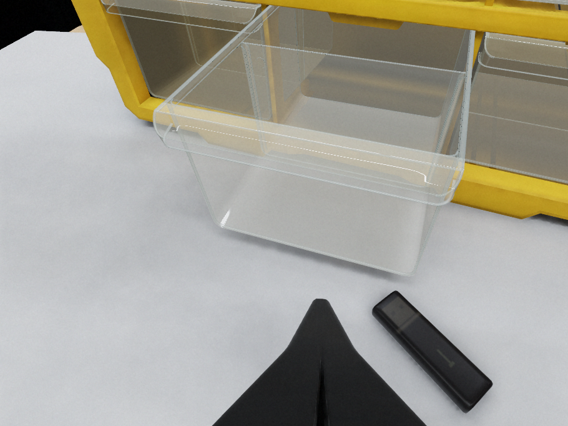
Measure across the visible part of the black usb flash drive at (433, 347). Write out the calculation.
Physical size ≈ 1.8 cm
Edge pixels: (417, 363), (445, 336)
Size in pixels = √((445 - 417)² + (363 - 336)²) = 39 px
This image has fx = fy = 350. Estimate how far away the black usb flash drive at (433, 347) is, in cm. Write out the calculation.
Distance = focal length · physical size / size in pixels = 350 · 1.8 / 39 = 16.2 cm
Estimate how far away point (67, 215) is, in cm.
23.2
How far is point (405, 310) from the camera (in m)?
0.175
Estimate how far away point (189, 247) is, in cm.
21.4
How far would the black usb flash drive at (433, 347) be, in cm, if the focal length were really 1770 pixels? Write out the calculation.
Distance = focal length · physical size / size in pixels = 1770 · 1.8 / 39 = 81.7 cm
